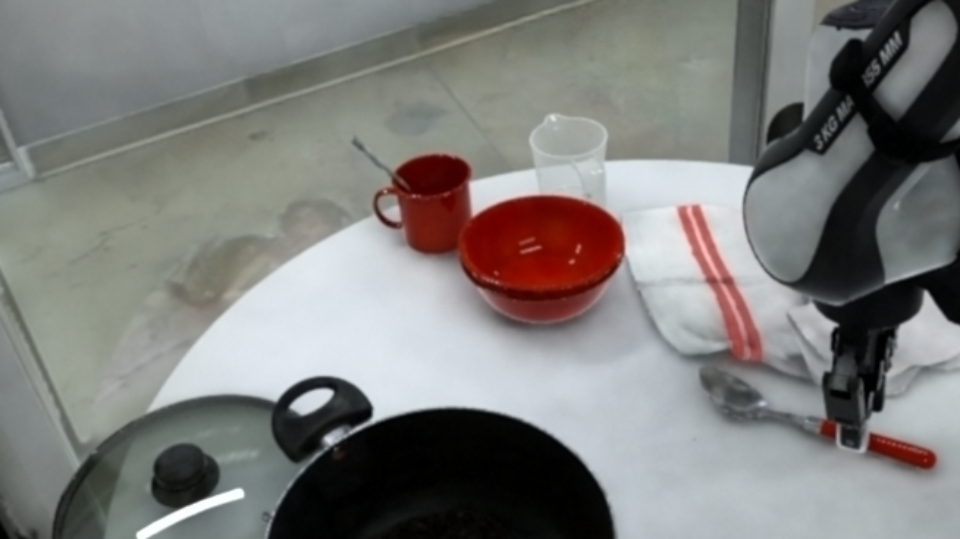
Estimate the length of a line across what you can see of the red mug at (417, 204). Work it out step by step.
Physical size ≈ 11.1 cm
Opposite edges: (372, 204), (472, 204)
Size in pixels = 472 - 372 = 100 px
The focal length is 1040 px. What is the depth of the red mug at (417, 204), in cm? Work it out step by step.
Depth = focal length · physical size / size in pixels = 1040 · 11.1 / 100 = 115.4 cm
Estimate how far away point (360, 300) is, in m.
1.104
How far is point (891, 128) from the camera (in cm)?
48.9
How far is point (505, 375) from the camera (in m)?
0.982
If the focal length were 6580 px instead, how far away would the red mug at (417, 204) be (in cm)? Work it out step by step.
Depth = focal length · physical size / size in pixels = 6580 · 11.1 / 100 = 730.4 cm
